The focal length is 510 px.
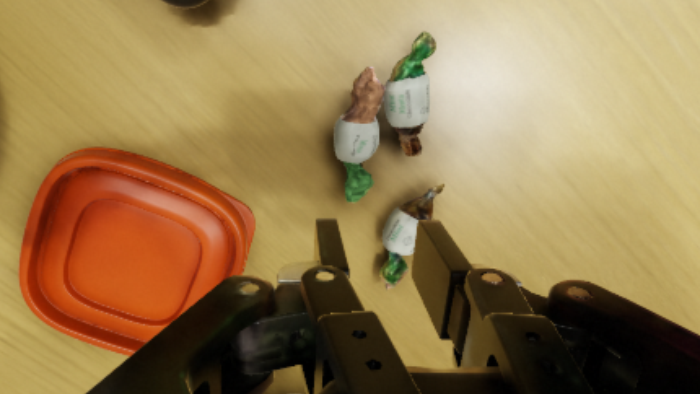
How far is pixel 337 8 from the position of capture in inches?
9.30

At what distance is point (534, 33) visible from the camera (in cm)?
25.2

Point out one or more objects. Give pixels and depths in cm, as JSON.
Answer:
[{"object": "candy", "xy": [352, 135], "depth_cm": 24.0}, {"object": "red lid", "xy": [150, 264], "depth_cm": 26.0}]

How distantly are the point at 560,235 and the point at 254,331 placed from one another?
22.2 centimetres

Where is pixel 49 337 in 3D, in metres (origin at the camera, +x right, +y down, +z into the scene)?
(-0.176, 0.082, 0.276)

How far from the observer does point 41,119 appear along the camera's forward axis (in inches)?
9.22

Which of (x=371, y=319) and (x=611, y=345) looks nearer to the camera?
(x=371, y=319)

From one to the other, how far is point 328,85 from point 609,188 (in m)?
0.156

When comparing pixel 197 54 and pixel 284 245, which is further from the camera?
pixel 284 245

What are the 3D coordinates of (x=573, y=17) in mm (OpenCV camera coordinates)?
(99, -81, 252)

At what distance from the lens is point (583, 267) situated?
300 millimetres

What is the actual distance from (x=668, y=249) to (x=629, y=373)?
0.210 metres

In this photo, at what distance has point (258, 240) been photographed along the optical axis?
0.887 feet

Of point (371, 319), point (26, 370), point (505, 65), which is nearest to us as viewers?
point (371, 319)

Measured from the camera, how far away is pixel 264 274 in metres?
0.278

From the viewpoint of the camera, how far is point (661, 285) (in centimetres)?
31.0

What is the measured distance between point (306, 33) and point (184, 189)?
0.093m

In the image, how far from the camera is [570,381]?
89mm
